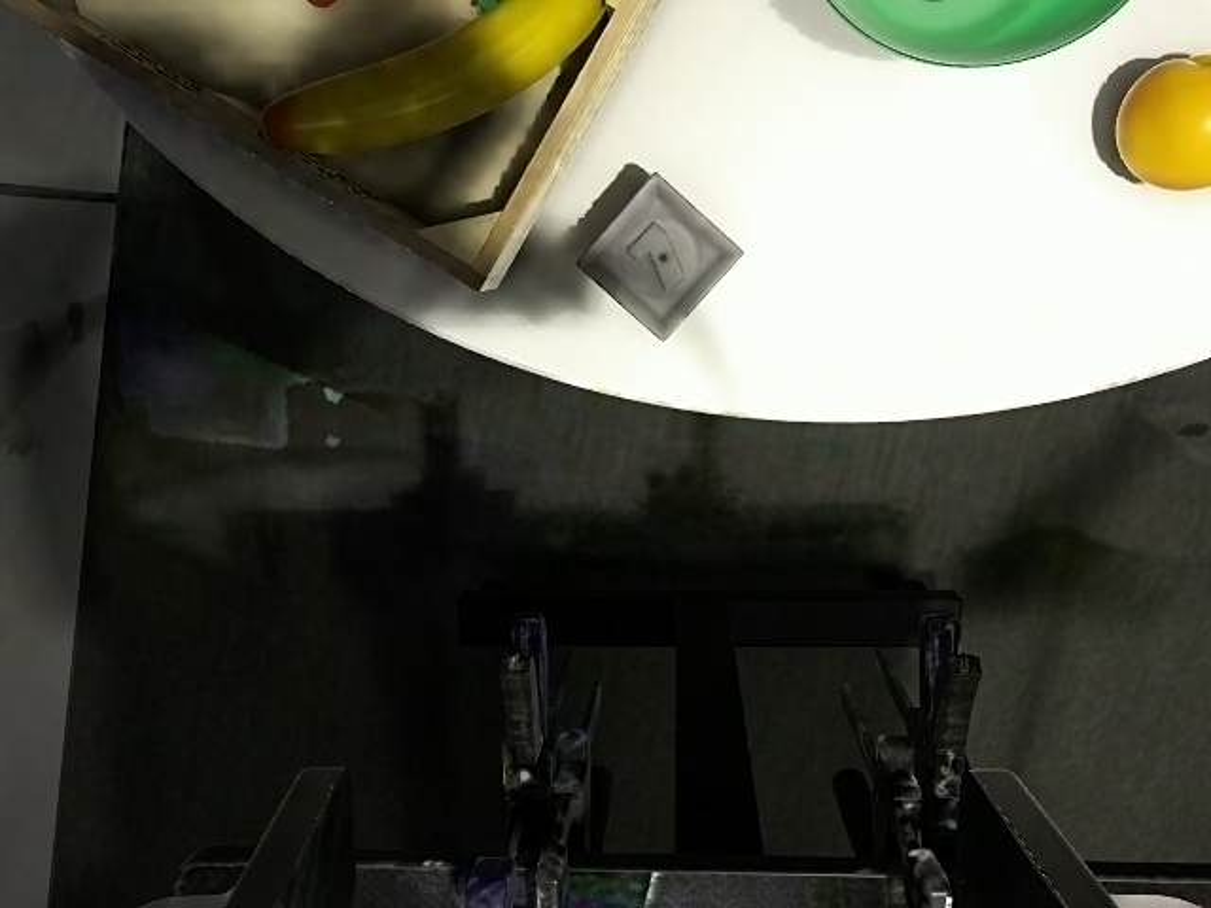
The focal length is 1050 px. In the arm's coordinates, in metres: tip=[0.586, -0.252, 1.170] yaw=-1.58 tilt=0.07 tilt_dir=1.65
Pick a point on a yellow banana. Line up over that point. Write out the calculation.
Yellow banana: pixel (341, 123)
Spot straight below the gripper: (673, 316)
Offset right in the picture: about -0.148 m
Offset up in the picture: about 0.136 m
Picture right, in the arm's axes = (cos(yaw), sin(yaw)) = (cos(-1.58), sin(-1.58)) = (-0.009, -1.000)
Picture up, in the arm's axes = (-sin(yaw), cos(yaw)) = (1.000, -0.009)
Move = offset right * picture right + offset up * picture up = -0.148 * (-0.009, -1.000) + 0.136 * (1.000, -0.009) = (0.137, 0.147) m
Goal = tip + move = (0.586, -0.252) + (0.137, 0.147) = (0.723, -0.105) m
Distance to move = sqrt(0.137^2 + 0.147^2) = 0.201 m
Lined up already (within 0.02 m)? 0.201 >= 0.02, so no
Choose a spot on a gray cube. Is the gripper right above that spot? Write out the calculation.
Gray cube: pixel (646, 279)
Spot straight below the gripper: (673, 316)
Offset right in the picture: about -0.012 m
Offset up in the picture: about 0.068 m
Picture right, in the arm's axes = (cos(yaw), sin(yaw)) = (cos(-1.58), sin(-1.58)) = (-0.009, -1.000)
Picture up, in the arm's axes = (-sin(yaw), cos(yaw)) = (1.000, -0.009)
Move = offset right * picture right + offset up * picture up = -0.012 * (-0.009, -1.000) + 0.068 * (1.000, -0.009) = (0.068, 0.011) m
Goal = tip + move = (0.586, -0.252) + (0.068, 0.011) = (0.654, -0.241) m
Distance to move = sqrt(0.068^2 + 0.011^2) = 0.069 m
Lined up (within 0.02 m)? 0.069 >= 0.02, so no
